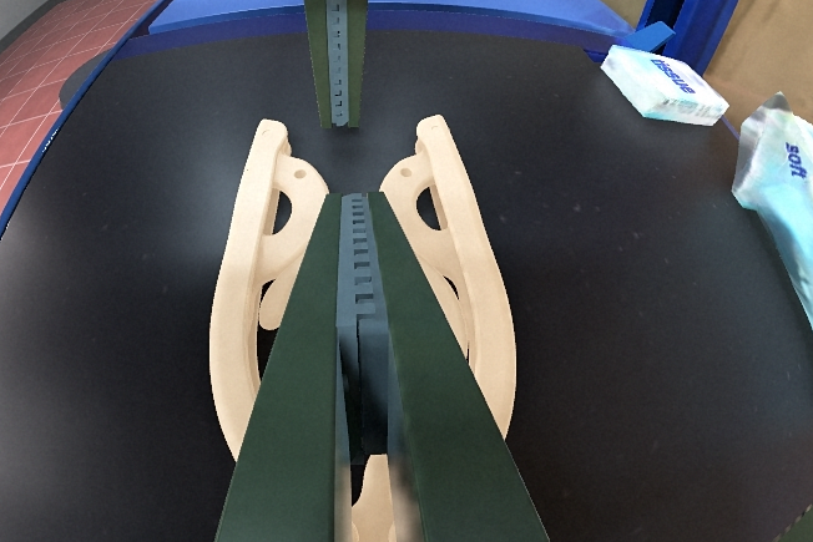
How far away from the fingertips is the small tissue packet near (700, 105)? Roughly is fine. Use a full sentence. From the end effector fingertips to the small tissue packet near (700, 105) it is 19 cm.
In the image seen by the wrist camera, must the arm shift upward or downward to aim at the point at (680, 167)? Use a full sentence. For the fingers to point right at the point at (680, 167), the wrist-cam view says move up.
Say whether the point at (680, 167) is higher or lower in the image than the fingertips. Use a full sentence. In the image, the point at (680, 167) appears higher than the fingertips.
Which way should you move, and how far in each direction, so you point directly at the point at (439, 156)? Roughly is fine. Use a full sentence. Depth aside, aligning with the point at (439, 156) needs a move of 3 cm to the right and 1 cm up.
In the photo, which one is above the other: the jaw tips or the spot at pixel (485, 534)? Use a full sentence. The jaw tips appear above the spot at pixel (485, 534) in the photo.
